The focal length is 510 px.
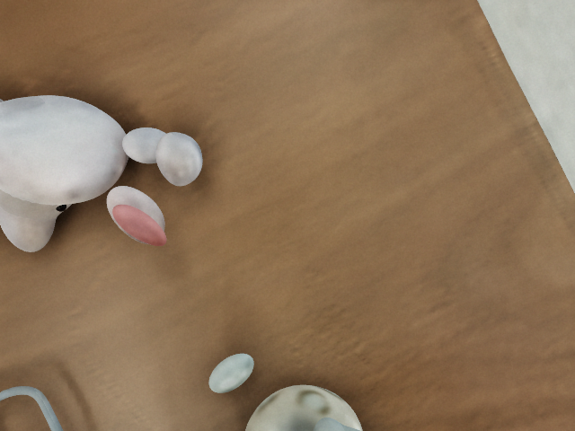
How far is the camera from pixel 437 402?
5.97 inches

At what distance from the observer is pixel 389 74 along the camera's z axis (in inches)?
5.91

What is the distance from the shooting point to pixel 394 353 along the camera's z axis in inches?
5.98

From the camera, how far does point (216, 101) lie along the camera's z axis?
15.2 centimetres

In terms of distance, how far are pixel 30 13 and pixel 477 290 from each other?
0.516 feet

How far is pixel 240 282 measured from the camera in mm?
153

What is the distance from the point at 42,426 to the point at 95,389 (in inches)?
0.80

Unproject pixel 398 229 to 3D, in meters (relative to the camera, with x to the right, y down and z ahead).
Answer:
(0.033, 0.004, 0.151)

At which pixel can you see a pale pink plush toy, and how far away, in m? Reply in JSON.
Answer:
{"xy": [41, 171], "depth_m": 0.125}

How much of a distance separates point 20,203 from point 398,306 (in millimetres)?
109

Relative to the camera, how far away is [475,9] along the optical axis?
0.489 feet

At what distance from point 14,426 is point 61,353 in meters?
0.027

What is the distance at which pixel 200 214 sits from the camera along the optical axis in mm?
153

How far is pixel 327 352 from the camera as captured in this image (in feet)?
0.501

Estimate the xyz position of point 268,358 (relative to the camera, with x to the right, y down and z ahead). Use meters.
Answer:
(-0.006, 0.043, 0.153)
